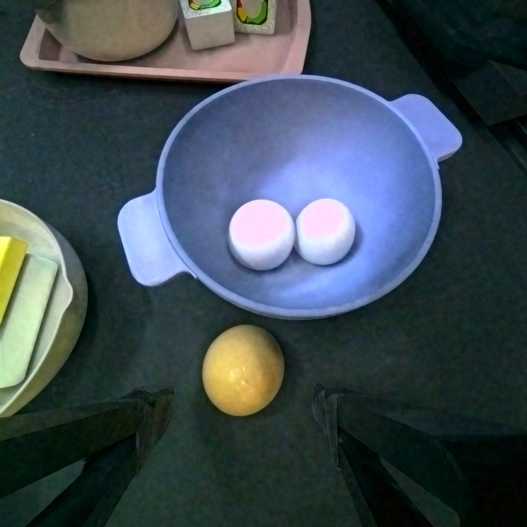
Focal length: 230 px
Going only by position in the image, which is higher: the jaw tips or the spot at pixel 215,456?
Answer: The jaw tips.
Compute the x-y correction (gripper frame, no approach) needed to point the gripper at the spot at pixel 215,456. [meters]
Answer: Left 0.015 m, down 0.034 m.
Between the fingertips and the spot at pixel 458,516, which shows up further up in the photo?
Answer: The fingertips.
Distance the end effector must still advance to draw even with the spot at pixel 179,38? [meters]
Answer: 0.089 m.
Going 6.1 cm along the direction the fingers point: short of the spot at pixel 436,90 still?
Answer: Yes.
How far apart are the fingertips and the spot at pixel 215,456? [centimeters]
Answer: 3.7 cm.
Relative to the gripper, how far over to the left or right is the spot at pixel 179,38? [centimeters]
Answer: Left 6.3 cm.
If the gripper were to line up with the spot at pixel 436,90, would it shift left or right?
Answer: Right.
